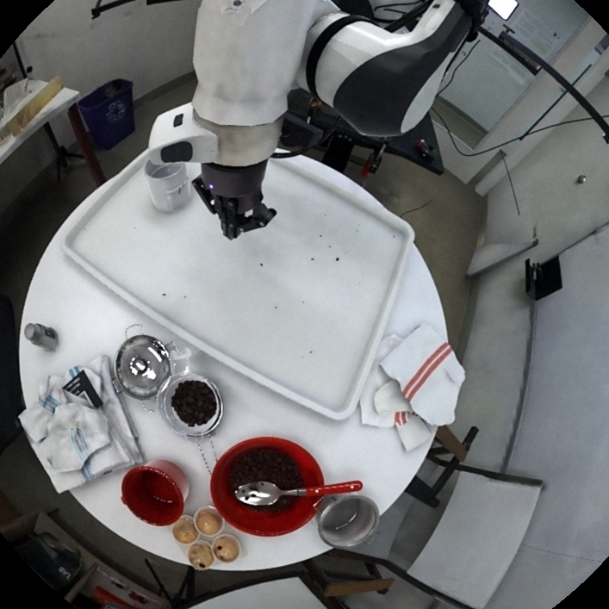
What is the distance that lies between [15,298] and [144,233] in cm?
135.6

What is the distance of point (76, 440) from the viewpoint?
0.871 ft

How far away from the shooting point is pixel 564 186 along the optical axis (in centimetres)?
91.0

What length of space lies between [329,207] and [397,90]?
1.391 feet

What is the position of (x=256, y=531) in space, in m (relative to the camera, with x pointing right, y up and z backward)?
(-0.073, -0.330, -0.295)

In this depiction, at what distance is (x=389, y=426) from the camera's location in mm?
440

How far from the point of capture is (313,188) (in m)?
0.57

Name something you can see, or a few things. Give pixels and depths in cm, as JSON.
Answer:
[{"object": "chair", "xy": [490, 528], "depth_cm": 46.6}, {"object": "spoon", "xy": [267, 489], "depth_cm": 34.6}, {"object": "pot lid", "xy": [133, 374], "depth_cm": 33.0}, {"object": "red bowl", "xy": [246, 519], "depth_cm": 31.0}, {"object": "piled cloth", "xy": [40, 414], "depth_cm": 25.2}, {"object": "red mug", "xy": [151, 487], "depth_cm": 31.7}]

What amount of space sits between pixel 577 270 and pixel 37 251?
267.0 centimetres

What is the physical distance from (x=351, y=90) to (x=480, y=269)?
170.6cm

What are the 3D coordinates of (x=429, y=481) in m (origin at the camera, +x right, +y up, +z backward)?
(0.545, -0.797, -0.938)

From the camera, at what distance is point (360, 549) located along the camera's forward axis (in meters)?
0.61

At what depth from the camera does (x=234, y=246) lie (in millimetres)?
483

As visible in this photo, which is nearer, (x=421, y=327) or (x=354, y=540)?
(x=354, y=540)

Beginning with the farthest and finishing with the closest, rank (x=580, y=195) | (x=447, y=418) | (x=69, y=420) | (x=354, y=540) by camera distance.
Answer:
(x=580, y=195) > (x=447, y=418) > (x=354, y=540) > (x=69, y=420)

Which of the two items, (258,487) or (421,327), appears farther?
(421,327)

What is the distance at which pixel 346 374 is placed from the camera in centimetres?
45.3

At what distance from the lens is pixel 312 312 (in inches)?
18.74
